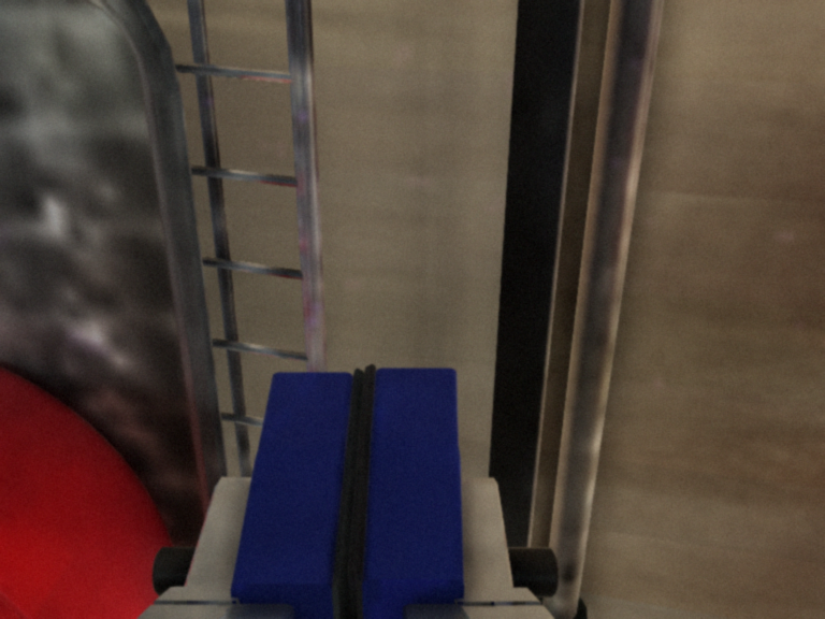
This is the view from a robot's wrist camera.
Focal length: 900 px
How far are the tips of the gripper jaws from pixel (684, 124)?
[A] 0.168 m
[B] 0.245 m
A
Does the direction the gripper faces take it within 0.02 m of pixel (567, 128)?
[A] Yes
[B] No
B
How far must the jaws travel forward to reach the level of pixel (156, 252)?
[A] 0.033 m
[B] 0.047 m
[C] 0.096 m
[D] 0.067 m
B
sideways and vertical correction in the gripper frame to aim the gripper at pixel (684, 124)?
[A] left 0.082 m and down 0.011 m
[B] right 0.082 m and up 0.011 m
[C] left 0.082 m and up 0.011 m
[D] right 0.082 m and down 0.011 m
D
